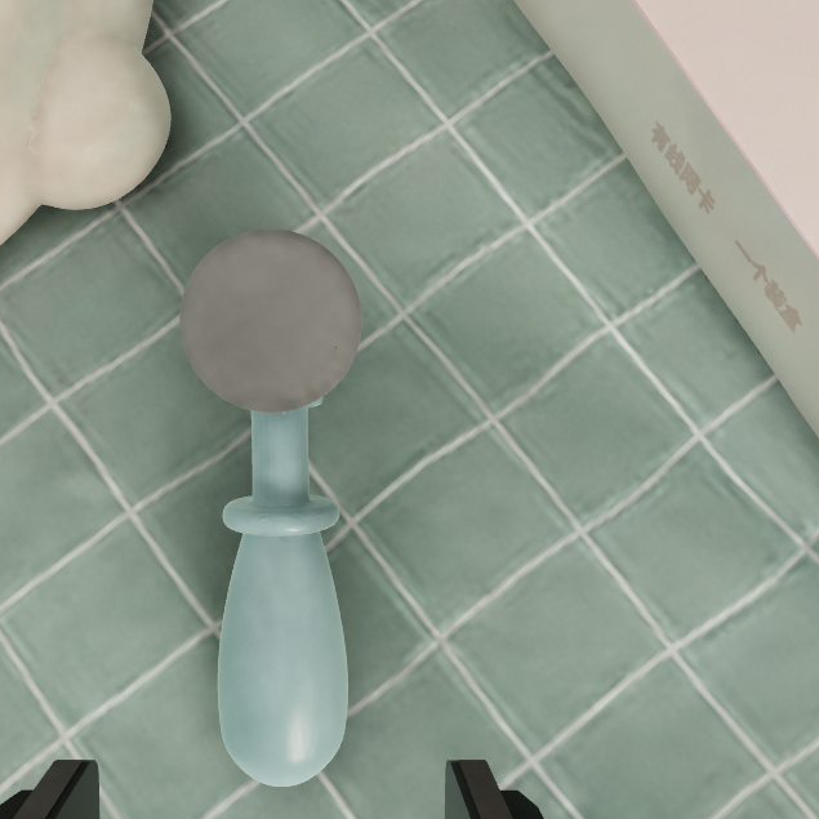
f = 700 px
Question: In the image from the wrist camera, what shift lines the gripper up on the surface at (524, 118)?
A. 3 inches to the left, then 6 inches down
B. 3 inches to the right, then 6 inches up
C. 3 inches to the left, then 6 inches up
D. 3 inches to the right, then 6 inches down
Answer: B

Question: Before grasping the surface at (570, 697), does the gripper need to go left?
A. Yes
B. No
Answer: B

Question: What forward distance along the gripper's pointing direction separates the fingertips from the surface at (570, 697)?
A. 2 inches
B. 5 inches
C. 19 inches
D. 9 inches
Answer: A

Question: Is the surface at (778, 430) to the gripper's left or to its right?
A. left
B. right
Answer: B

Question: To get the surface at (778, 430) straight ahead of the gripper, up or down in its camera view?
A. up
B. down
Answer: A

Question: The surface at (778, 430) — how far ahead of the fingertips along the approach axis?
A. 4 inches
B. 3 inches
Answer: B

